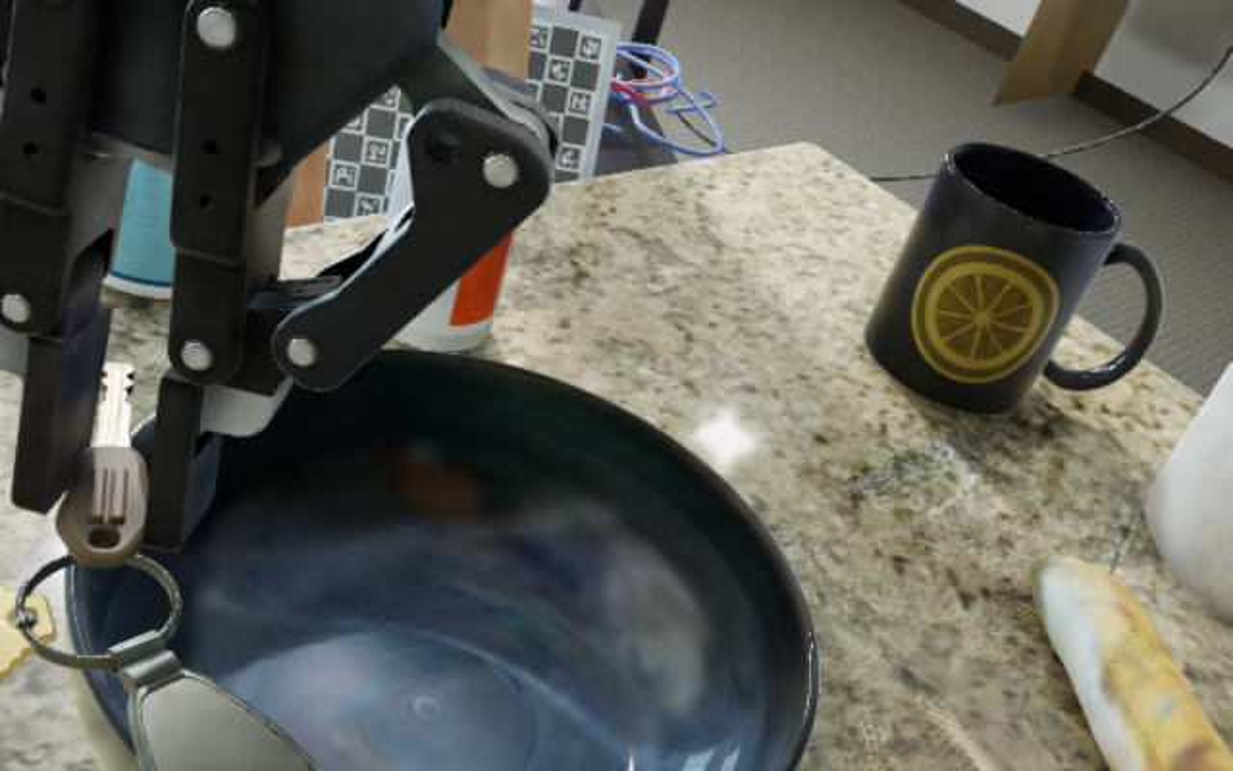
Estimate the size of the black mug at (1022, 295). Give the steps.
Real size ≈ 12.3 cm
Edges: (905, 240), (1146, 354)
Size in pixels = √((1146 − 905)² + (354 − 240)²) = 267 px
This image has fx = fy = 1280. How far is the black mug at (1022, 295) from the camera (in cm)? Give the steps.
Depth = focal length × real size ÷ size in pixels = 1280 × 12.3 ÷ 267 = 59.0 cm
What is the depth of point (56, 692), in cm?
34.1
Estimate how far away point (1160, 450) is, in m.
0.615
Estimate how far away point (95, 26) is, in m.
0.193
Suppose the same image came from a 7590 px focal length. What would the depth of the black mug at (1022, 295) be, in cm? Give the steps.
Depth = focal length × real size ÷ size in pixels = 7590 × 12.3 ÷ 267 = 349.7 cm
